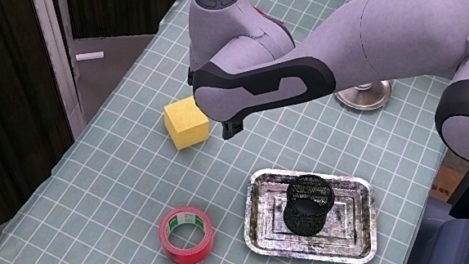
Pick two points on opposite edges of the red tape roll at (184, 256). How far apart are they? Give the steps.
Actual size ≈ 9.9 cm
Opposite edges: (160, 239), (212, 232)
Size in pixels = √((212 − 160)² + (239 − 232)²) = 52 px
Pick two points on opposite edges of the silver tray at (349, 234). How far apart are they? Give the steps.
Actual size ≈ 25.8 cm
Opposite edges: (245, 209), (375, 222)
Size in pixels = √((375 − 245)² + (222 − 209)²) = 131 px
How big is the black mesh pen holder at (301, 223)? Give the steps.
Actual size ≈ 12.8 cm
Opposite edges: (293, 233), (319, 176)
Size in pixels = √((319 − 293)² + (233 − 176)²) = 63 px
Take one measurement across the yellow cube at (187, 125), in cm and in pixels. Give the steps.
Actual size ≈ 9.7 cm
Opposite edges: (178, 101), (195, 143)
Size in pixels = √((195 − 178)² + (143 − 101)²) = 45 px
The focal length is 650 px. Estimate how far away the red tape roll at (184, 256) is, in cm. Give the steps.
Distance = focal length × actual size ÷ size in pixels = 650 × 9.9 ÷ 52 = 123.8 cm
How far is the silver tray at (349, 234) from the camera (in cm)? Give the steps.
Distance = focal length × actual size ÷ size in pixels = 650 × 25.8 ÷ 131 = 128.0 cm
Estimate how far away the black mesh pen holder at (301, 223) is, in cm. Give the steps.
Distance = focal length × actual size ÷ size in pixels = 650 × 12.8 ÷ 63 = 132.1 cm
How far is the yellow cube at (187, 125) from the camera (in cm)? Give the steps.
Distance = focal length × actual size ÷ size in pixels = 650 × 9.7 ÷ 45 = 140.1 cm
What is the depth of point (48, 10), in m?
1.400
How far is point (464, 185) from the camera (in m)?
1.659
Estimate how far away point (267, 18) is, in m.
1.002
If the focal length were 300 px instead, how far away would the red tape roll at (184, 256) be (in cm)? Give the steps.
Distance = focal length × actual size ÷ size in pixels = 300 × 9.9 ÷ 52 = 57.1 cm
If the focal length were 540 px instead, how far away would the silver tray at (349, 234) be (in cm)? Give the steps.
Distance = focal length × actual size ÷ size in pixels = 540 × 25.8 ÷ 131 = 106.4 cm
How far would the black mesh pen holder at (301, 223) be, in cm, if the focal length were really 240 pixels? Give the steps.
Distance = focal length × actual size ÷ size in pixels = 240 × 12.8 ÷ 63 = 48.8 cm
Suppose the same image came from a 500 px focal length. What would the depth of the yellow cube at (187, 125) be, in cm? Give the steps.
Distance = focal length × actual size ÷ size in pixels = 500 × 9.7 ÷ 45 = 107.8 cm
